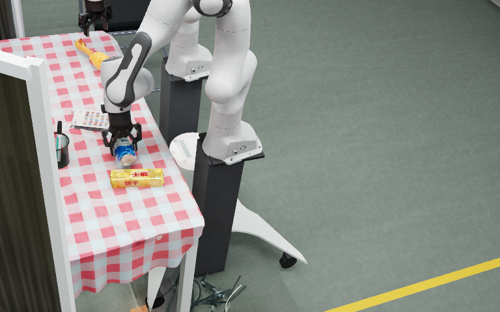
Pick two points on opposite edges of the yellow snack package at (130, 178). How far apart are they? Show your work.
True size ≈ 17.7 cm
Edges: (110, 178), (163, 178)
Apparent size = 163 - 110 = 53 px
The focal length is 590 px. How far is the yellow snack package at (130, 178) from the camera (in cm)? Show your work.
Depth = focal length × true size / apparent size = 590 × 17.7 / 53 = 197.0 cm
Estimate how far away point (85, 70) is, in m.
2.40
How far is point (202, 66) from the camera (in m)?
2.46
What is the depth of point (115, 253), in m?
1.81
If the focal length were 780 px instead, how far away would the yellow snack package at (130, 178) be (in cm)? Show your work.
Depth = focal length × true size / apparent size = 780 × 17.7 / 53 = 260.5 cm
